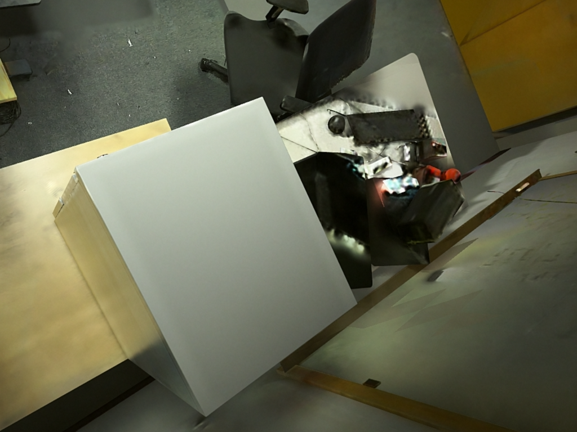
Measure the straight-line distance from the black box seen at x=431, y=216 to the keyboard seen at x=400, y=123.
2.5 ft
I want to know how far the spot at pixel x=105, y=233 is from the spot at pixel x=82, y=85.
5.8 ft
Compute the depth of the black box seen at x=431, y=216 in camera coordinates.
5.4 ft
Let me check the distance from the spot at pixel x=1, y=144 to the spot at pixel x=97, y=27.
2.5 ft
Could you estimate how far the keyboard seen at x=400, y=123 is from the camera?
7.4 ft
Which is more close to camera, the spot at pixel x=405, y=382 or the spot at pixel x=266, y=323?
the spot at pixel x=266, y=323
